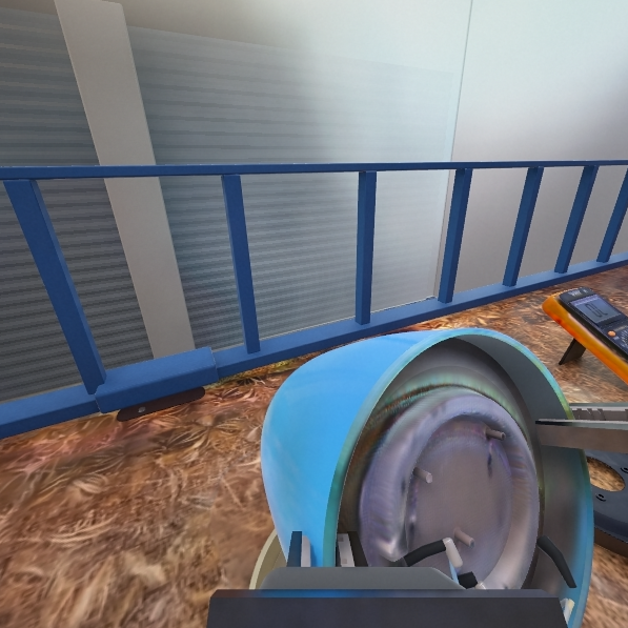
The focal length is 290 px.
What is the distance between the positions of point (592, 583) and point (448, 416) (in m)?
0.224

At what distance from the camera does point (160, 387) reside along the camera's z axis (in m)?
0.407

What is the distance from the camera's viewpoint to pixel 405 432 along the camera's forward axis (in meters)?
0.125

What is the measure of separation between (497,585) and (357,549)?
0.088 metres

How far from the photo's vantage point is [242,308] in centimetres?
44.2

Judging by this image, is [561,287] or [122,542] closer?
[122,542]

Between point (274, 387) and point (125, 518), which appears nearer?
point (125, 518)

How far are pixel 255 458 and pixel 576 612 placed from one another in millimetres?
260

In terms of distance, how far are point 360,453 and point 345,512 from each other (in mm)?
22

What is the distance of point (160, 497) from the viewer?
28.5 cm

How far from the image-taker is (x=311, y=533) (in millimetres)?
103

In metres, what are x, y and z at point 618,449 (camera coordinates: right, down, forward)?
(0.142, 0.063, 0.141)

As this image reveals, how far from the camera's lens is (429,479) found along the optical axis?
0.401 ft

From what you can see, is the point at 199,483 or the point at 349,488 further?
the point at 199,483

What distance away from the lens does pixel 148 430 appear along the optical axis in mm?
361

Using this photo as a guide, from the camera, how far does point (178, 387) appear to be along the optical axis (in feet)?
1.372

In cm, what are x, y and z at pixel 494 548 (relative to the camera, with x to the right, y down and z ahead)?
(8.5, 11.0, 14.3)
